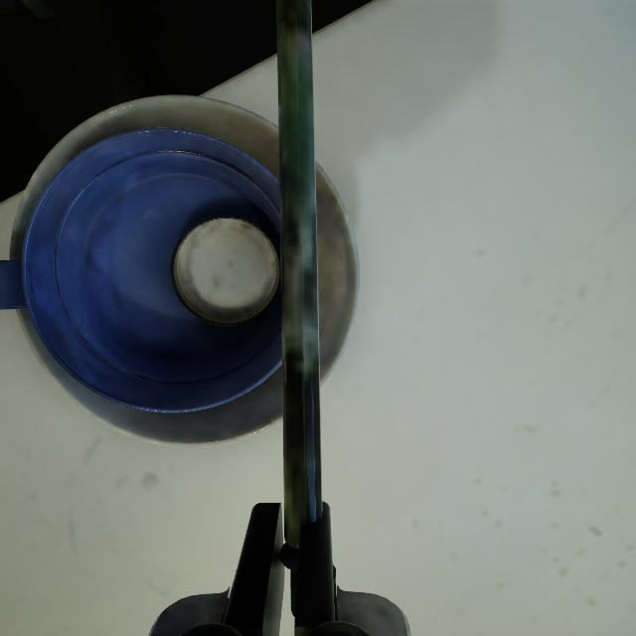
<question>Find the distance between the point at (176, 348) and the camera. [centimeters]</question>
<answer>approx. 24.0cm</answer>
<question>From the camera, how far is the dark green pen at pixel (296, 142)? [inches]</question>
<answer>approx. 4.4in</answer>
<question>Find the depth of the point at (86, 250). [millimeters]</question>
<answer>approx. 225mm</answer>
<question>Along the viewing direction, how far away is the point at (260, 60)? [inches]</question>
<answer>approx. 44.5in</answer>
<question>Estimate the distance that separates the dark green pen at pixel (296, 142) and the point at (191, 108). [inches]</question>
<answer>approx. 4.0in</answer>
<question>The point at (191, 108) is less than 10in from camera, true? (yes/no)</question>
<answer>yes</answer>
